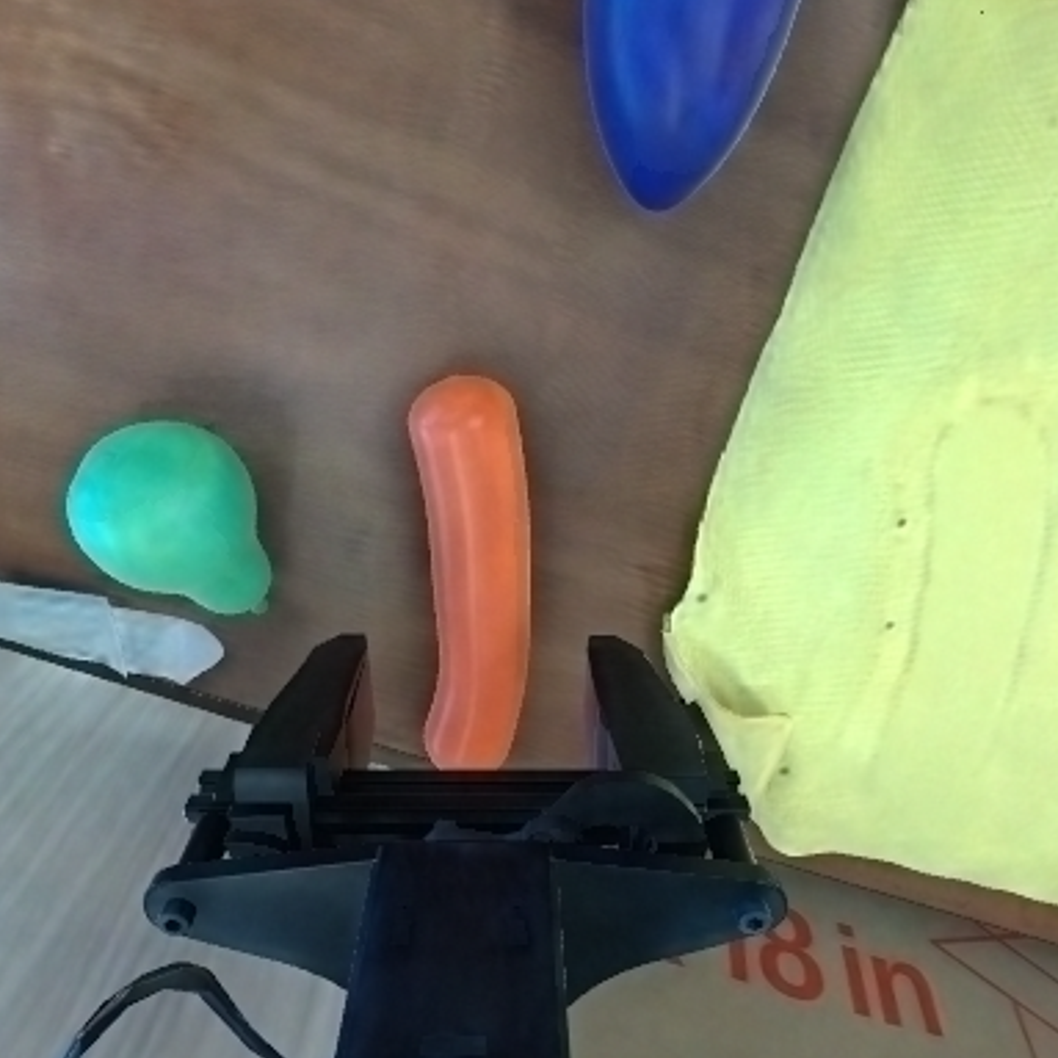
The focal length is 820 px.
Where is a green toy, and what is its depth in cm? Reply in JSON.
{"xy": [136, 484], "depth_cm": 17.5}
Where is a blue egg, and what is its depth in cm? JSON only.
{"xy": [669, 45], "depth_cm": 13.9}
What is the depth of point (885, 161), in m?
0.176
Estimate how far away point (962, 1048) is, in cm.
25.0
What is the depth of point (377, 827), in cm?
14.8
